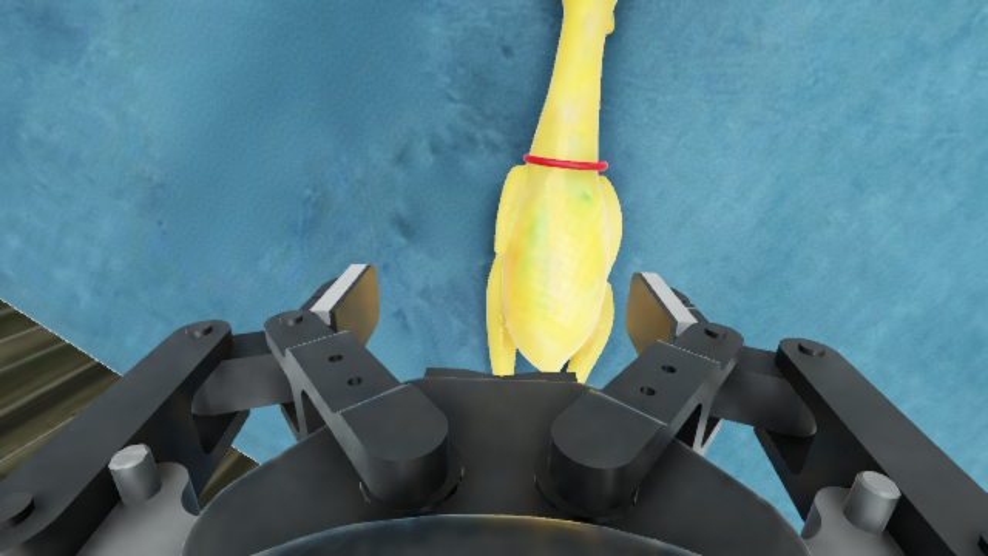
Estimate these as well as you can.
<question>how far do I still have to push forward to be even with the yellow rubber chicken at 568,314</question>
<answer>About 7 centimetres</answer>
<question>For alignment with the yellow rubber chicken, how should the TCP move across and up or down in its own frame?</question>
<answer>4 centimetres to the right; 5 centimetres down</answer>
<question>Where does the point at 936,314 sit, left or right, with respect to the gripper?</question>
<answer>Right</answer>
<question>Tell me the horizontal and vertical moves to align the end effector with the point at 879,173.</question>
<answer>22 centimetres to the right; 2 centimetres up</answer>
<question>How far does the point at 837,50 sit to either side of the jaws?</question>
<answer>18 centimetres to the right</answer>
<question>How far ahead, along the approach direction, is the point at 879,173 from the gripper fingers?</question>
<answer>About 13 centimetres</answer>
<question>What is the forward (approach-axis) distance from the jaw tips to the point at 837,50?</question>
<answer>About 14 centimetres</answer>
